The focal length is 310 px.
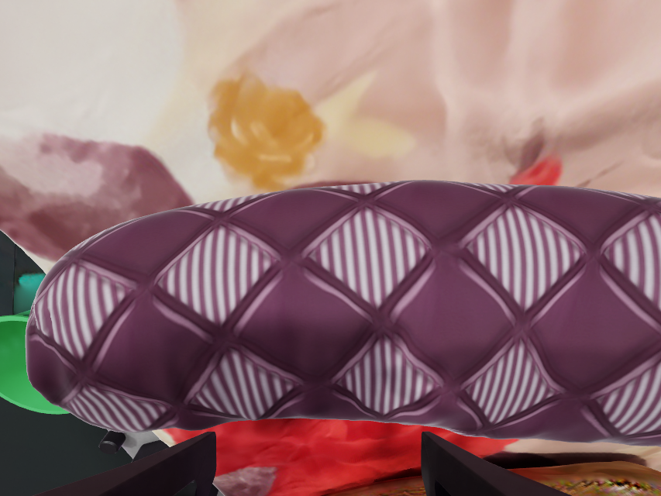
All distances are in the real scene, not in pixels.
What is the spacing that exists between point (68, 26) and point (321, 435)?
422 mm

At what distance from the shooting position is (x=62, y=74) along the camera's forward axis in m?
0.213

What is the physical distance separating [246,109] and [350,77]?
0.083 meters

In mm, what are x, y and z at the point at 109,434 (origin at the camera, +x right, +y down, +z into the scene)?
(-465, 394, 671)

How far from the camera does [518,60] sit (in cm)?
20.4

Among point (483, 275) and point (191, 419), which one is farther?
point (191, 419)

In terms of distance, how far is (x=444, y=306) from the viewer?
0.542 ft

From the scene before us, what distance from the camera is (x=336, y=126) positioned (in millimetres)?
249

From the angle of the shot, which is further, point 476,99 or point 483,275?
point 476,99

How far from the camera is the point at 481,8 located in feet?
0.650

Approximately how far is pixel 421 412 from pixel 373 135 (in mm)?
200

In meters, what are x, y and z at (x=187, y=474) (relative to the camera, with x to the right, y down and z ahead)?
(-0.039, 0.061, 0.085)

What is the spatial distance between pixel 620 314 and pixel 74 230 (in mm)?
375

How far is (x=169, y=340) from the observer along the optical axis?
6.91 inches

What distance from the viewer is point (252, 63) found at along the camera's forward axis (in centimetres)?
23.0

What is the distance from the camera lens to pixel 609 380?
0.163 metres

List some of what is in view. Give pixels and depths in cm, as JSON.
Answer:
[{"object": "purple diamond pattern bolster", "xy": [634, 349], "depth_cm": 15.7}]
